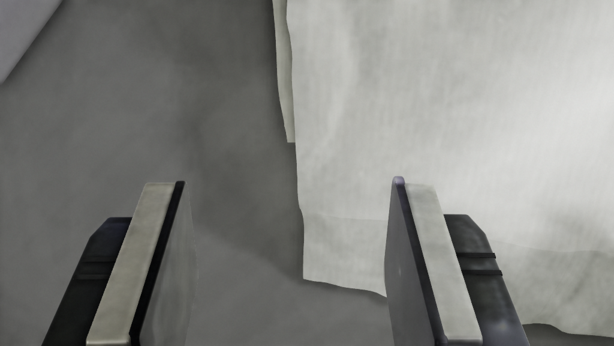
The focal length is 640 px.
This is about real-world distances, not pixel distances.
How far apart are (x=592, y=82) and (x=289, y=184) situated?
3.64 inches

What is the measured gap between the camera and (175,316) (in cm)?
9.5

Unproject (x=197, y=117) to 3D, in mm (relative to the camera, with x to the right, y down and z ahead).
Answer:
(-34, -17, 196)

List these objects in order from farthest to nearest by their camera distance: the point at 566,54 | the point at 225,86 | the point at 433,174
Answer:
the point at 225,86
the point at 433,174
the point at 566,54

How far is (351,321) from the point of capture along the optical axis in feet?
0.736

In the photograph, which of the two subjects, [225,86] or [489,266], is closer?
[489,266]

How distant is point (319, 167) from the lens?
0.540 feet

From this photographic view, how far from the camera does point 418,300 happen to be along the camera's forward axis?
0.083 meters

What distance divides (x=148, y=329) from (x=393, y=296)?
4.1 centimetres

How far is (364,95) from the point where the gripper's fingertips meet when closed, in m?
0.055

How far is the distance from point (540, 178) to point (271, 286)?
10.2 centimetres

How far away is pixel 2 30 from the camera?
16.1 centimetres

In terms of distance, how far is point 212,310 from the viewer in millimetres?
236

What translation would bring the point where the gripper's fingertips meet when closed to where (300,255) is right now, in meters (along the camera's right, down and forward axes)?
(0.000, 0.018, 0.104)

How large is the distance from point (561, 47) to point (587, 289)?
7.3cm

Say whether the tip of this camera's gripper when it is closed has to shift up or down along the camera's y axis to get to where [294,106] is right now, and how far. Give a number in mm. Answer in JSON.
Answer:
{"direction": "up", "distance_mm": 26}

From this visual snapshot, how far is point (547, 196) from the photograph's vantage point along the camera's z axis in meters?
0.164

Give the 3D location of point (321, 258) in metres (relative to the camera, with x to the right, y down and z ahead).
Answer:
(0.005, 0.027, 0.202)

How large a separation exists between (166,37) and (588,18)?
0.367 ft

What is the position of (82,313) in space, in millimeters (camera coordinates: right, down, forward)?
(-29, 18, 82)

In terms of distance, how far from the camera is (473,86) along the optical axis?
15.4 cm

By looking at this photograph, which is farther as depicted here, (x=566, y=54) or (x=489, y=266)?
(x=566, y=54)

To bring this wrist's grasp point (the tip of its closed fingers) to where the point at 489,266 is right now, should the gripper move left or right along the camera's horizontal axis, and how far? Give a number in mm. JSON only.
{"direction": "right", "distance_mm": 28}

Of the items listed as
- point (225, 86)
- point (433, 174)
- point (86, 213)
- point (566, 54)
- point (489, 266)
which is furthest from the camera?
point (86, 213)

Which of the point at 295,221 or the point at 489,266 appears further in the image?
the point at 295,221

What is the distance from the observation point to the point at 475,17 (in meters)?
0.144

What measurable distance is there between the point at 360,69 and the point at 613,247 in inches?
3.23
